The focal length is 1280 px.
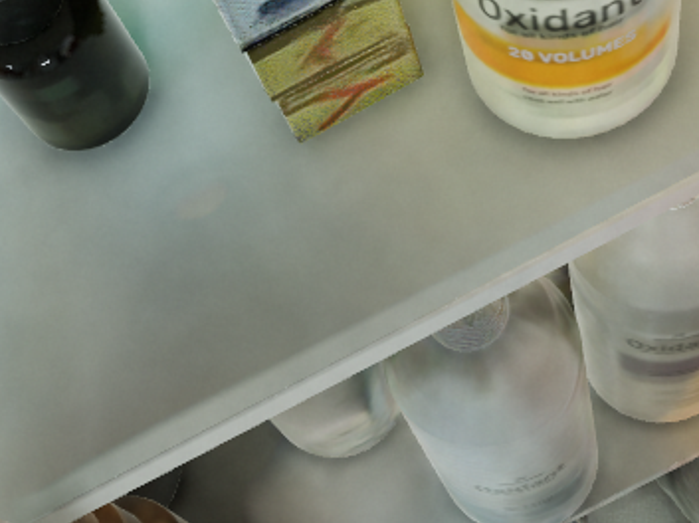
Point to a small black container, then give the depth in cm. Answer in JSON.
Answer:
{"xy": [101, 98], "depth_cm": 40.7}

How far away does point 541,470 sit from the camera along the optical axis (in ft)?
1.954

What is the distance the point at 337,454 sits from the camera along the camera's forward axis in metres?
0.740

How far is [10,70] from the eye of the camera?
38.3 centimetres

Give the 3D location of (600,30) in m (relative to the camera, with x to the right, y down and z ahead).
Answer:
(0.066, -0.061, 0.339)

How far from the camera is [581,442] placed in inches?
24.25

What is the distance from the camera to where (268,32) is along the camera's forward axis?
359 mm

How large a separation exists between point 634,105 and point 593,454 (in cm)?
32.7

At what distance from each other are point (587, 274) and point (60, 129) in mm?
254

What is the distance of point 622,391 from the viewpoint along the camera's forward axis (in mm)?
682

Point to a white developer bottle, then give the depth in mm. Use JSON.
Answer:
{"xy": [539, 456], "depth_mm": 575}

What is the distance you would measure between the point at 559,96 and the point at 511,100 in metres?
0.017

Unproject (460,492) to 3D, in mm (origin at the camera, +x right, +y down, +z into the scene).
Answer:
(56, 117, 648)

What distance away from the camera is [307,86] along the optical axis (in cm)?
38.9

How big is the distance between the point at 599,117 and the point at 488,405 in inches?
6.72

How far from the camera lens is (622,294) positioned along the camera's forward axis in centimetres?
55.5
